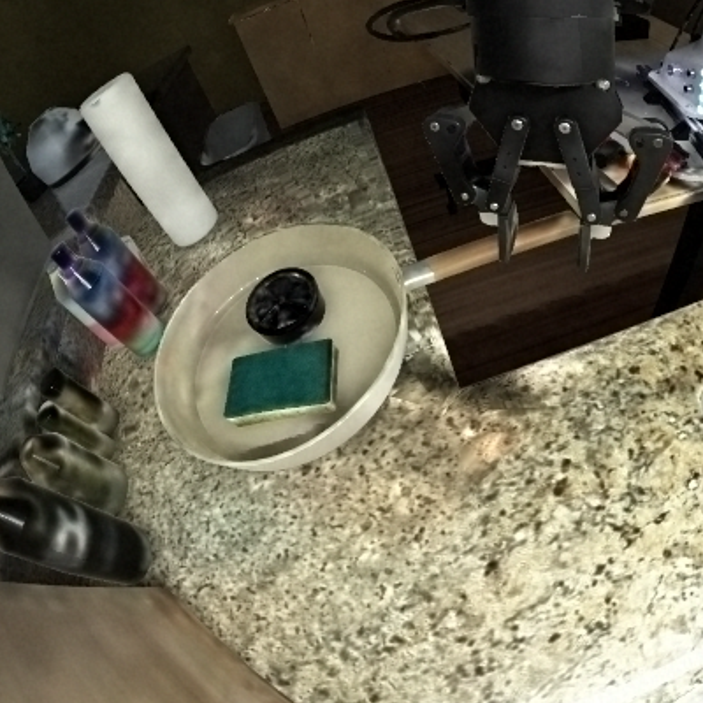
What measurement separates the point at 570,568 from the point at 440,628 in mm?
110

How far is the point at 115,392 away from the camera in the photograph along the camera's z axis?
1.827ft

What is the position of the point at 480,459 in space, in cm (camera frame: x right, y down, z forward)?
(10.6, 9.0, 35.1)

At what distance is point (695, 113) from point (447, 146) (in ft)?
1.849

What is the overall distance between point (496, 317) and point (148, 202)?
1152 mm

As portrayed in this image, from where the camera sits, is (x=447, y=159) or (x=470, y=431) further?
(x=470, y=431)

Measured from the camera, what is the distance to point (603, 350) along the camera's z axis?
0.360 meters

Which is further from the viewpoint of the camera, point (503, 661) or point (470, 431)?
point (470, 431)

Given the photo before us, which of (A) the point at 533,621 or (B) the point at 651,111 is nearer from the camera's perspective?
(A) the point at 533,621

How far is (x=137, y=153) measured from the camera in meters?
0.528

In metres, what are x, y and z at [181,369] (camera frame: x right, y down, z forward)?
(-0.200, 0.021, 0.499)

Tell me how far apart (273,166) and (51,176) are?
54.3cm

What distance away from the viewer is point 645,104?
1.798 feet

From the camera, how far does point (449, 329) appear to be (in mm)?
1467

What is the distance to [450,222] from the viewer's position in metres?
1.742

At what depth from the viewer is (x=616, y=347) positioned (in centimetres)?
35.7

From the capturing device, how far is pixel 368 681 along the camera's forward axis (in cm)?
28.4
